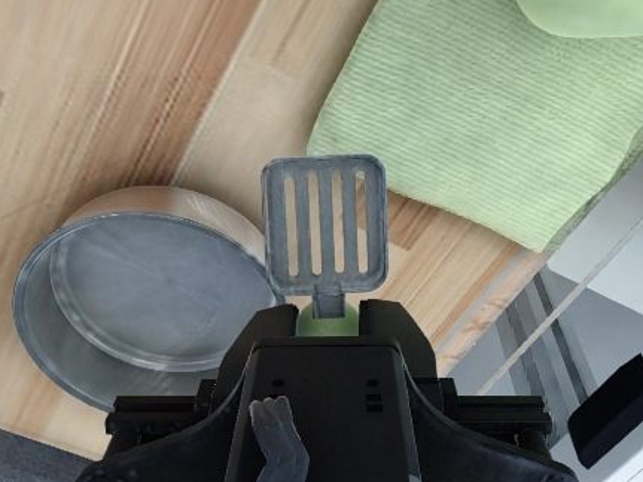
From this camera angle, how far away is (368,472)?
101mm

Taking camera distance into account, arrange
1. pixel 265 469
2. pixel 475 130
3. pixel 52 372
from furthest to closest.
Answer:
1. pixel 52 372
2. pixel 475 130
3. pixel 265 469

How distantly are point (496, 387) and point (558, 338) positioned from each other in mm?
557

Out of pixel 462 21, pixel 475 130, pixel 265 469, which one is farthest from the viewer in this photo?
pixel 475 130

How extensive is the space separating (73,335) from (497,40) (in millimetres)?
195

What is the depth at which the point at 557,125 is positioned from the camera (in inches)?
9.36

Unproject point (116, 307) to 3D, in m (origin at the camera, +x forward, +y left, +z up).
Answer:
(0.291, 0.082, -0.027)

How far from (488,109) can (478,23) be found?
3.0 centimetres

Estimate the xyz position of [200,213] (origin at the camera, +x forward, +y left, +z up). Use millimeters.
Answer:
(246, 41, 9)

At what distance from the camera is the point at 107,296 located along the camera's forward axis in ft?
0.94

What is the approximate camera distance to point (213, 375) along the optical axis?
299 mm

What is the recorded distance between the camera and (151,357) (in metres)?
0.30

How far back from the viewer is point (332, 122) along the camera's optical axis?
239mm

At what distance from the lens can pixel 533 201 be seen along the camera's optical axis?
10.02 inches

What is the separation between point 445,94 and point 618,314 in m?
0.84

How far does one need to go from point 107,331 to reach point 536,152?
0.18 meters

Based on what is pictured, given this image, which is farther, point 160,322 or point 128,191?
point 160,322

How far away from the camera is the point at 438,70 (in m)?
0.23

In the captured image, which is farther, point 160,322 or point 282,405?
point 160,322

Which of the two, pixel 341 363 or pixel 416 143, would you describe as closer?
pixel 341 363

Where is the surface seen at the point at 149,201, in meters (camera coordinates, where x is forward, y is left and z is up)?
(0.245, 0.058, 0.013)

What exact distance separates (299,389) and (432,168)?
0.471ft

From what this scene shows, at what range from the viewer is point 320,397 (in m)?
0.12
